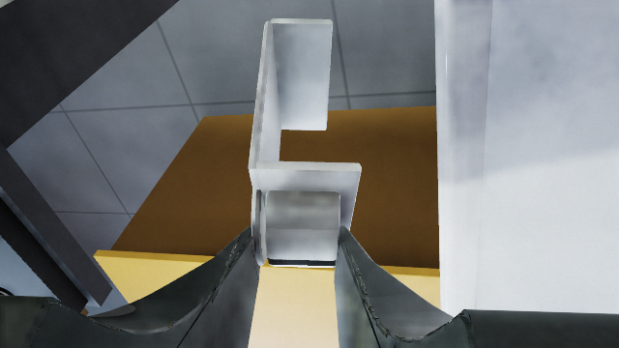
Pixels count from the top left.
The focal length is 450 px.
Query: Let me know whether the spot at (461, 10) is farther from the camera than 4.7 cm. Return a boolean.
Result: True
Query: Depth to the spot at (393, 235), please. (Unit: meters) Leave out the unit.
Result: 1.160
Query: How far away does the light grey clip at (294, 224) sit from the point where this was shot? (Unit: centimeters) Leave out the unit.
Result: 13.1
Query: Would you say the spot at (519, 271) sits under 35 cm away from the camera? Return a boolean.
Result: True
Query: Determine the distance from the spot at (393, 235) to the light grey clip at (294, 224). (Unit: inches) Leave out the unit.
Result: 41.8
